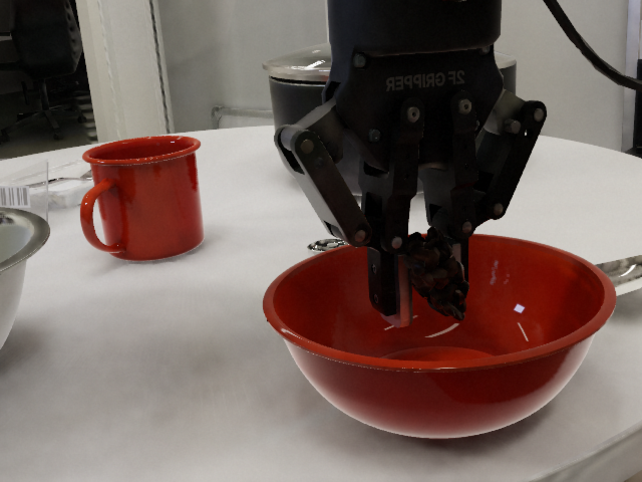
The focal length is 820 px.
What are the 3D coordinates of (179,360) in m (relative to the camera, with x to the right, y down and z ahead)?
(-0.081, 0.068, 0.464)

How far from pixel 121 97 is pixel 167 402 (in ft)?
6.188

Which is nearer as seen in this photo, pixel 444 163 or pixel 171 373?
pixel 444 163

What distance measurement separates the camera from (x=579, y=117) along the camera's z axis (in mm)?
1584

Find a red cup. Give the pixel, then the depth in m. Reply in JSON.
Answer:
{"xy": [166, 225], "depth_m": 0.623}

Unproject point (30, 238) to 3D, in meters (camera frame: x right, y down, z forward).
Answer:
(-0.159, -0.001, 0.446)

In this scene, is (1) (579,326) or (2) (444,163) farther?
(1) (579,326)

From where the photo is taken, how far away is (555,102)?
5.265 ft

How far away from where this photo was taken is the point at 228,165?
93.3cm

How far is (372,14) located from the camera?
1.065 ft

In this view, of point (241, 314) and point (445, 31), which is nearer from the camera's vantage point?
point (445, 31)

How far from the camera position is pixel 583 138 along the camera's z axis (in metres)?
1.590

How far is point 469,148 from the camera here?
1.193ft

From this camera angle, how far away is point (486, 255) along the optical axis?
1.483ft

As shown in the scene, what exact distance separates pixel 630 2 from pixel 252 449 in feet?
4.356

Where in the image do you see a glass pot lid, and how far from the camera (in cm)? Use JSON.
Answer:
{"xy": [320, 67], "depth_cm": 71.4}

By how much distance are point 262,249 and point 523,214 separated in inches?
8.54

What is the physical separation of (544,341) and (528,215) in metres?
0.269

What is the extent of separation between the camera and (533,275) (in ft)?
1.423
